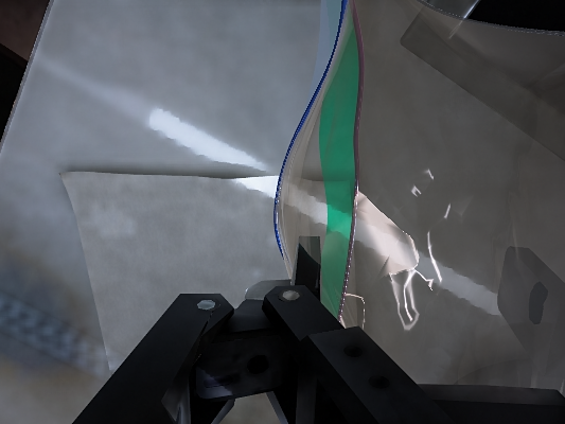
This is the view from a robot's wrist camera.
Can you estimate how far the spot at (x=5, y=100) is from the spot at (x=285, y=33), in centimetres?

Around 126.3 centimetres, point to point.

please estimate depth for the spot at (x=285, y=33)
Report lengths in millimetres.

Maybe 249 millimetres.

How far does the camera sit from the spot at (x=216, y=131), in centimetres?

Roughly 27.9 centimetres from the viewpoint.

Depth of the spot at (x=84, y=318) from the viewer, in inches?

About 14.2 inches.

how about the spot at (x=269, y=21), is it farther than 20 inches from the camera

No

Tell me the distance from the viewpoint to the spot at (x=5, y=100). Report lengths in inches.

The camera is 51.3 inches from the spot at (x=5, y=100).

